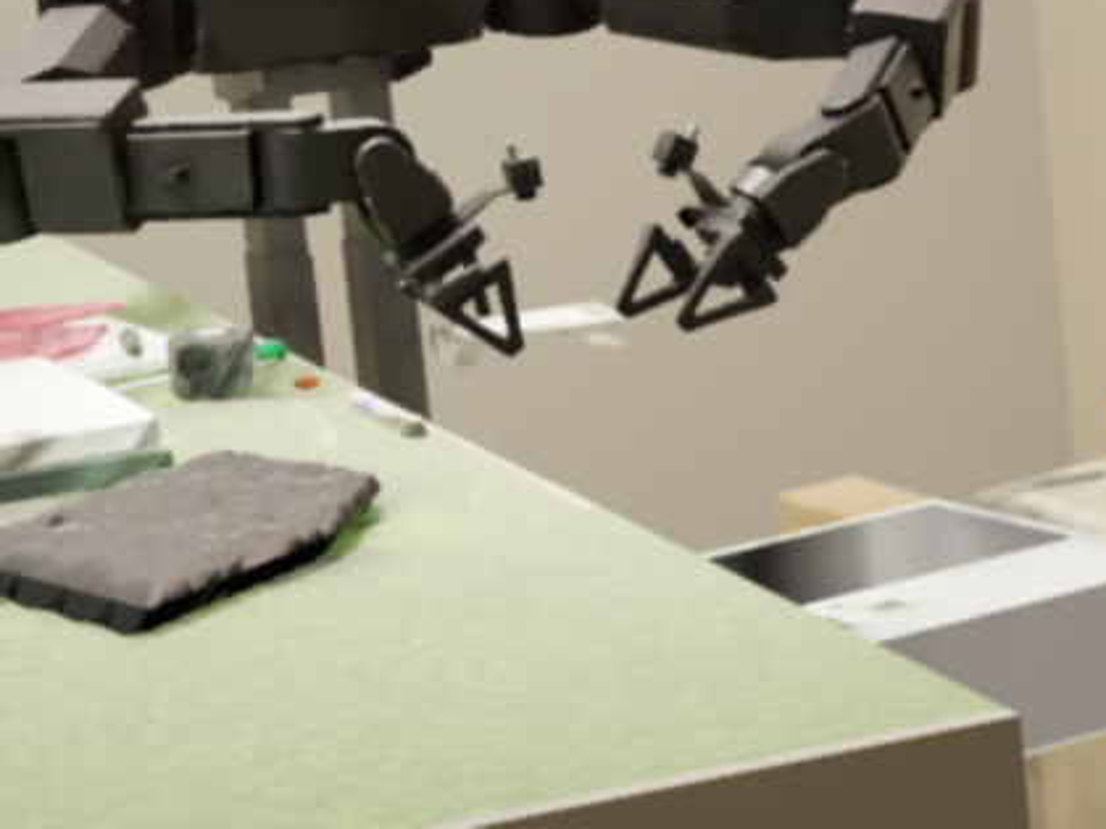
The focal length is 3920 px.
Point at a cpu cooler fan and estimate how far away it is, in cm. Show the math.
Location: (196, 372)
Edge pixels: (169, 367), (278, 359)
Size in pixels = √((278 − 169)² + (367 − 359)²) = 109 px
Physical size ≈ 8.4 cm
Depth = focal length × physical size ÷ size in pixels = 3920 × 8.4 ÷ 109 = 302.1 cm
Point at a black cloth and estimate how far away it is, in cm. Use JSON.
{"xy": [154, 559], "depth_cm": 232.8}
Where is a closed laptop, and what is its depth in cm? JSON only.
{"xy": [53, 427], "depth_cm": 270.4}
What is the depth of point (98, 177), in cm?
300.7
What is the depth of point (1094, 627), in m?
3.019
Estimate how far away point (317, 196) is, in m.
2.992
